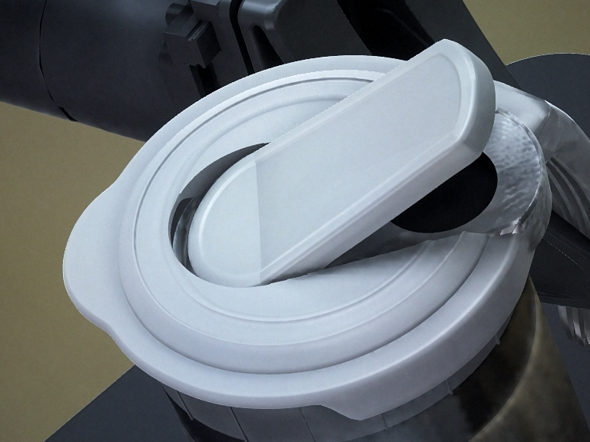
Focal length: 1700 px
What's the as-the-crow-flies distance from point (87,298) to the flask lid at (283,265) (centimetres)? Just the number.
=> 4.1
What's the depth to point (253,359) (centimetres)? Just the number.
=> 30.5
camera to the flask lid at (283,265) distance pls
Measure in centimetres. Just the number.
=> 31.3
i need the depth for point (512,392)
Measure in centimetres. Just the number.
=> 33.5
What is the depth value of point (191,211) (centimetres)? Just the number.
=> 33.9
